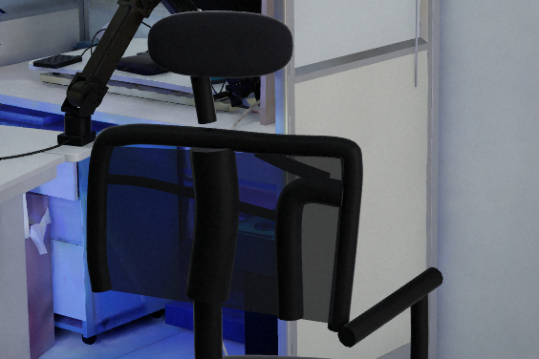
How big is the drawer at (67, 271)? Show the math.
Actual size ~ 21.4 cm
Endpoints: (66, 242), (69, 316)
Size in the image = sqrt((69 - 66)**2 + (316 - 242)**2) = 74 px
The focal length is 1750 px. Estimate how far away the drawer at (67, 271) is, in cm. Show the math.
Depth = focal length * actual size / size in the image = 1750 * 21.4 / 74 = 506.1 cm
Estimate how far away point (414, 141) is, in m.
4.476
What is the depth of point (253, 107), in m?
4.235
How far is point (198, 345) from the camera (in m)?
3.149
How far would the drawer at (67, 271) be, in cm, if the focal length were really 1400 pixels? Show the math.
Depth = focal length * actual size / size in the image = 1400 * 21.4 / 74 = 404.9 cm
